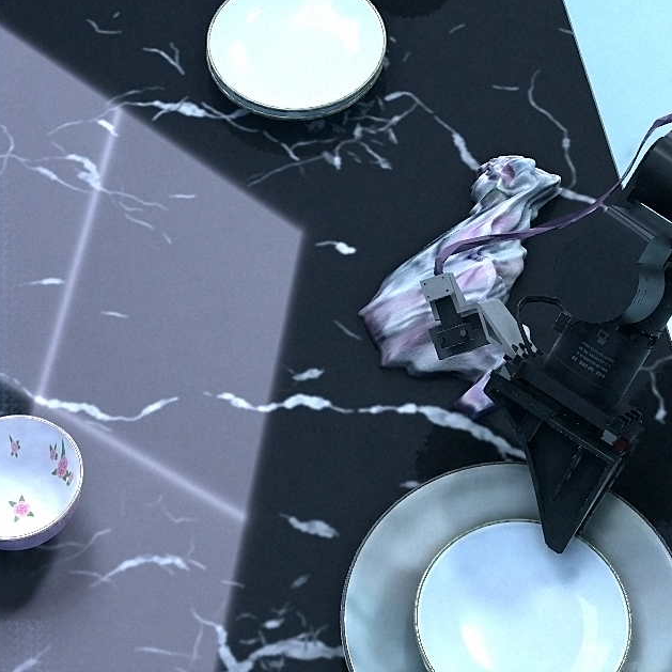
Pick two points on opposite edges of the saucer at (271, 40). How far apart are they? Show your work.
Physical size: about 14.4 cm
Edge pixels: (206, 42), (386, 42)
Size in pixels = 386 - 206 = 180 px
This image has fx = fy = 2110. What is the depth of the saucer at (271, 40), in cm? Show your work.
Depth = focal length * physical size / size in pixels = 2110 * 14.4 / 180 = 168.8 cm
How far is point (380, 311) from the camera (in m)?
1.557
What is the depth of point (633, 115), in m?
2.743
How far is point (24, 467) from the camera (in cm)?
146.1
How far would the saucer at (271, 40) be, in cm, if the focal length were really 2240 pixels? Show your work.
Depth = focal length * physical size / size in pixels = 2240 * 14.4 / 180 = 179.2 cm
